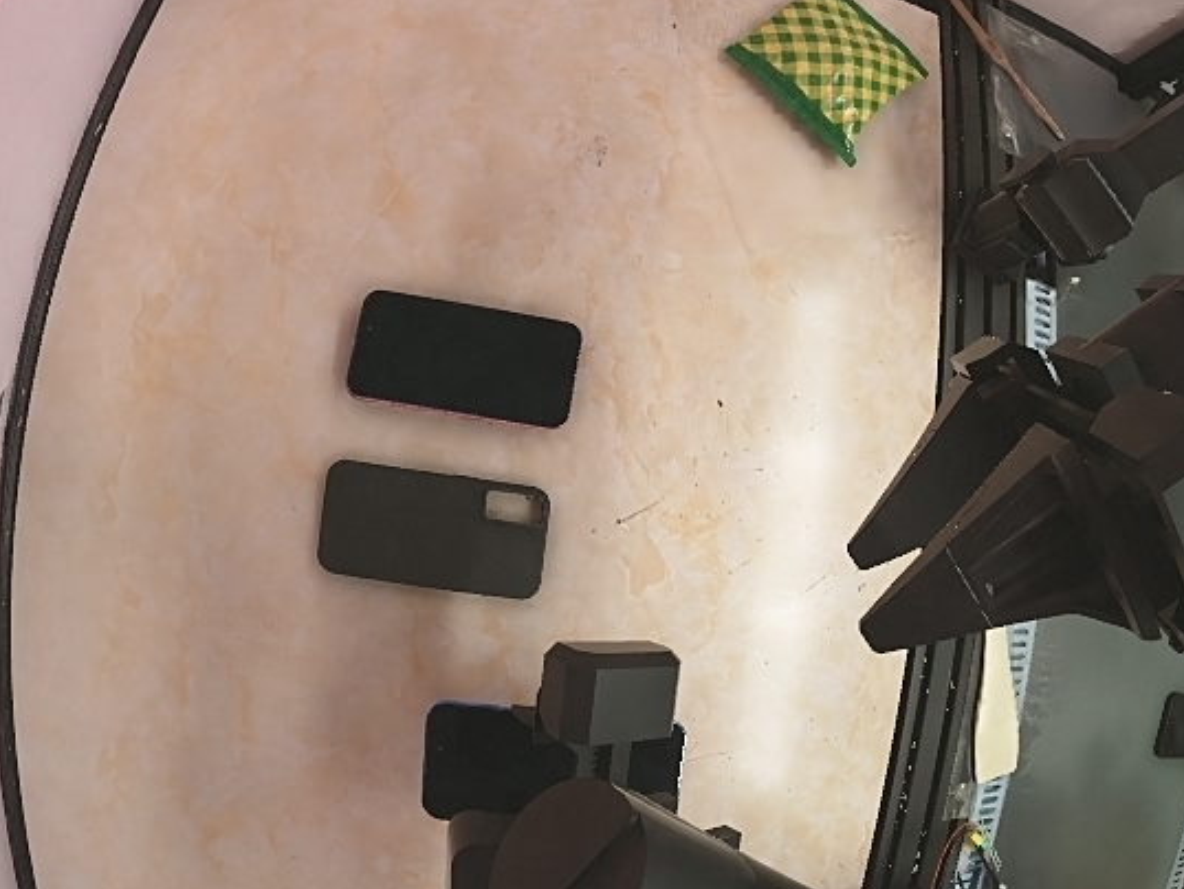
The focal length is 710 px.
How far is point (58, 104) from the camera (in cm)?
35.9
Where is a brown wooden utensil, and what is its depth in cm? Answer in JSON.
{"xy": [1048, 122], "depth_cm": 59.4}
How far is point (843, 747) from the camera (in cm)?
51.5
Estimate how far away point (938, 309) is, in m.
0.552
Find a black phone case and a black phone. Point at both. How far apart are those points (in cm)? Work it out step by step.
Black phone case: pixel (456, 555), depth ≈ 43.9 cm
Black phone: pixel (529, 390), depth ≈ 44.1 cm
Gap across the image ≈ 11.6 cm
Depth gap = 44.1 - 43.9 = 0.2 cm
Straight-line distance = √(gap across the image² + depth gap²) = √(11.6² + 0.2²) = 11.6 cm
